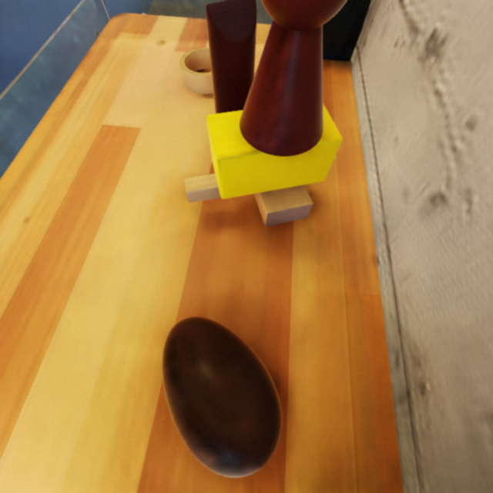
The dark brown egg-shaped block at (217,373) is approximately 4 cm in width.
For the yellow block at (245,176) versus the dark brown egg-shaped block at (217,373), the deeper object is the yellow block.
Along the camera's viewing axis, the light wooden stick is 14 cm out.
